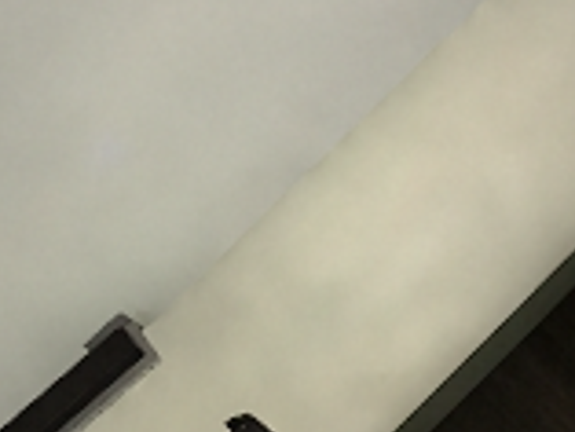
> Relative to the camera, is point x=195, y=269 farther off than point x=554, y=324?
no
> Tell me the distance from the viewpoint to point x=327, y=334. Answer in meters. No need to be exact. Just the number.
2.2
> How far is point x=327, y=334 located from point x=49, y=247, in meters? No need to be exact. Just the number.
0.6
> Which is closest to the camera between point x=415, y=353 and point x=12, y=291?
point x=12, y=291
